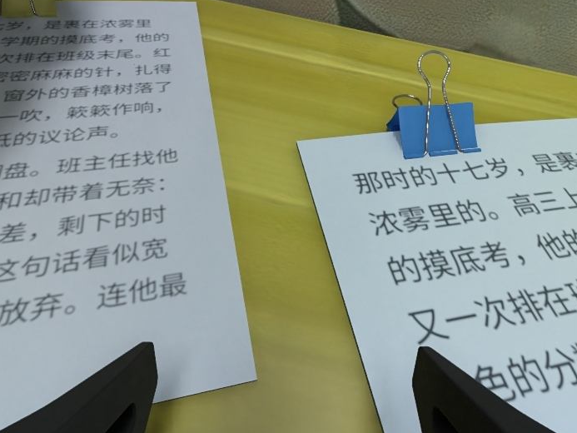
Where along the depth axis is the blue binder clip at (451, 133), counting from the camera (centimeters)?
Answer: 22.5
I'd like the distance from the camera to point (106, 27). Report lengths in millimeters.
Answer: 278
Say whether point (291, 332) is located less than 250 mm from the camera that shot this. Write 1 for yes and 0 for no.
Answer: 1
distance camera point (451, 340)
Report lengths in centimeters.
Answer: 15.8
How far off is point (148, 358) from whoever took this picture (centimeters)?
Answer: 10.1
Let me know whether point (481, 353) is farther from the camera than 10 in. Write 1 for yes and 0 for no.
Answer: 0
